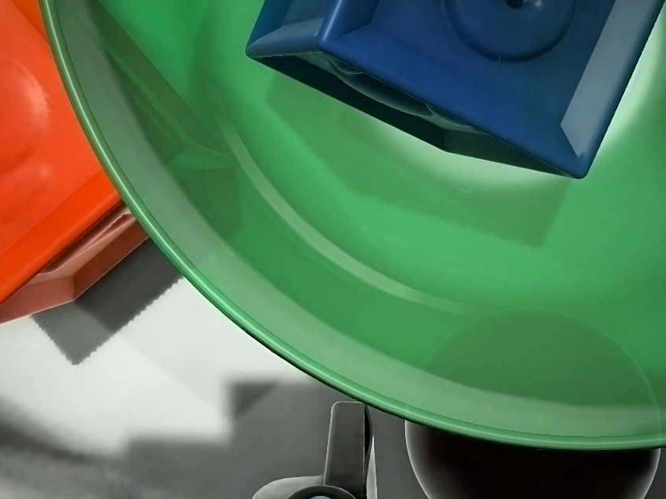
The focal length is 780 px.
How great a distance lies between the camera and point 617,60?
135 millimetres

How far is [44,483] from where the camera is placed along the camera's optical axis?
19.9 cm

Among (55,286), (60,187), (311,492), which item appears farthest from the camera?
(55,286)

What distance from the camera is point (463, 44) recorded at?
0.421ft

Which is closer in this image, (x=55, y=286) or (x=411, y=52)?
(x=411, y=52)

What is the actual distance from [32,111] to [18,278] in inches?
1.19

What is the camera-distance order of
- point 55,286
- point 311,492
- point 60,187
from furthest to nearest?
1. point 55,286
2. point 60,187
3. point 311,492

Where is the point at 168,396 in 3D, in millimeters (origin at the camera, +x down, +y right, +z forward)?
(37, -41, 197)

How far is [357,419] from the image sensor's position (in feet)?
0.488

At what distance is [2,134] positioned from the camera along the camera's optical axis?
0.143m

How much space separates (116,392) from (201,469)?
29mm

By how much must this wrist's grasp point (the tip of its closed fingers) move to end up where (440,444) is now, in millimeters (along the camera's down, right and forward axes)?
(-1, -21, -16)

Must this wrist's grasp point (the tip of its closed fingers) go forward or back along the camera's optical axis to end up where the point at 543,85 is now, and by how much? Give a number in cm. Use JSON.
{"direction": "back", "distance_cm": 3.2}

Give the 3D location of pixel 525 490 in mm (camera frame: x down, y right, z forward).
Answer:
(44, 35, 142)

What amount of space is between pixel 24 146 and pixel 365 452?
0.082 metres

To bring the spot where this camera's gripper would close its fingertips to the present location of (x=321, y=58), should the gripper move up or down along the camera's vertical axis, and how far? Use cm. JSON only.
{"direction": "up", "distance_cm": 7.5}

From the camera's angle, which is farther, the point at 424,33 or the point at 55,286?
the point at 55,286

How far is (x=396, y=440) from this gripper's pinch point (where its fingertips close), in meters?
0.039

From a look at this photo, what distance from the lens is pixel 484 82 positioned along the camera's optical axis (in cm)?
13.1

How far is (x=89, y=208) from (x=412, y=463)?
83 millimetres

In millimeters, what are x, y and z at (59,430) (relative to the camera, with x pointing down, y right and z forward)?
(46, -69, 198)

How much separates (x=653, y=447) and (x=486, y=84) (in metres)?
0.063

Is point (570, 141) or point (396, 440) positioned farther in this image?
point (396, 440)

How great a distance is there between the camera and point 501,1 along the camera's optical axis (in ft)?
0.422

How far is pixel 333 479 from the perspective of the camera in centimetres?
12.7

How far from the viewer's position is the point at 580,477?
140 mm
